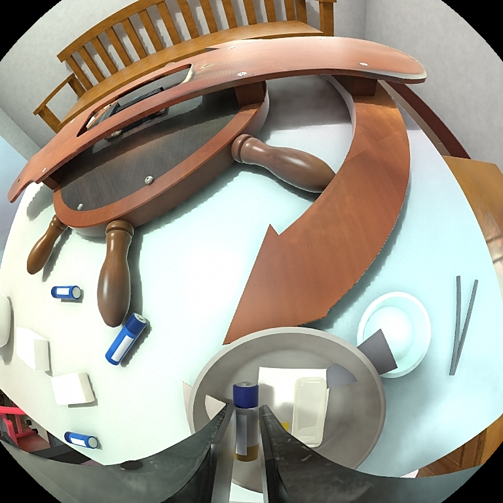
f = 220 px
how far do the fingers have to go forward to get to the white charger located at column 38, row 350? Roughly 3.9 cm.
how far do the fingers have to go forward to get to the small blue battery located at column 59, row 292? Roughly 8.1 cm.
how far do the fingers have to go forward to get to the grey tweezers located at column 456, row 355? Roughly 0.6 cm.
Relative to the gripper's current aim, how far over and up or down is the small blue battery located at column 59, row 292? Jog 20.1 cm left and 0.8 cm up.
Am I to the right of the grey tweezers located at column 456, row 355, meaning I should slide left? no
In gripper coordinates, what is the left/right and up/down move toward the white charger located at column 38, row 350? The gripper should go 24.0 cm left and 5.1 cm down.
